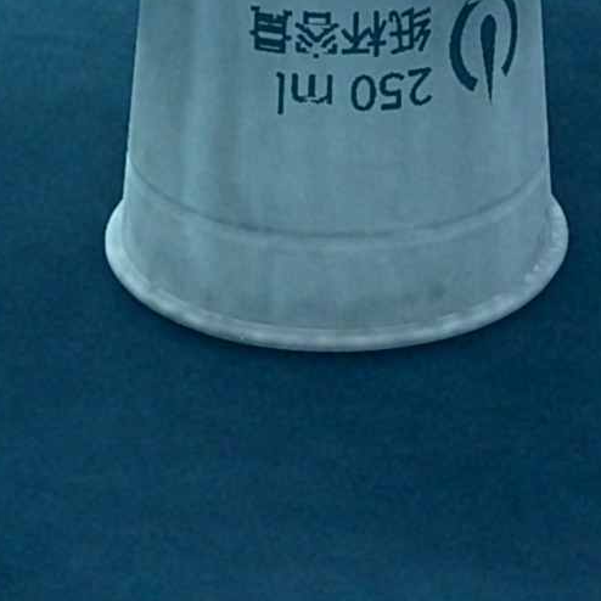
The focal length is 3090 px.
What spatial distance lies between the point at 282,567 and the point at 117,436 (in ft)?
0.134

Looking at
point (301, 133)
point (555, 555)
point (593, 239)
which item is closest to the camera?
point (555, 555)

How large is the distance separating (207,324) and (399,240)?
3.1 cm

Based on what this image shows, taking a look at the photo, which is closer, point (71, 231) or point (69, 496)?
point (69, 496)

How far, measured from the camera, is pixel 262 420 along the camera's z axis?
0.438m

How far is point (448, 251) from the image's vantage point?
454 mm

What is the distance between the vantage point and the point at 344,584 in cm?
40.1

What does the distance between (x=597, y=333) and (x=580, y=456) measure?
0.117 ft

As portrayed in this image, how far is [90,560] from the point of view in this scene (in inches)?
15.99

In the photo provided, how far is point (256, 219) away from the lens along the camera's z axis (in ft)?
1.475

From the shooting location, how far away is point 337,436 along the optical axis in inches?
17.10

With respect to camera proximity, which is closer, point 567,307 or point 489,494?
point 489,494

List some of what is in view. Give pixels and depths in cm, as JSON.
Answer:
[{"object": "white cup", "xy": [258, 162], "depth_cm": 44.6}]

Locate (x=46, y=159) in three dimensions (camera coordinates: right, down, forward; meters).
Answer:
(-0.042, -0.023, 0.513)

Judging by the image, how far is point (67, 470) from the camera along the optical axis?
0.426m

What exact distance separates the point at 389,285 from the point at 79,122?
0.306 feet

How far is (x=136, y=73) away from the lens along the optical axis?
1.526 ft

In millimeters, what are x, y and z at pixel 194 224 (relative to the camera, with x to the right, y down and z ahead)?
(-16, -11, 456)
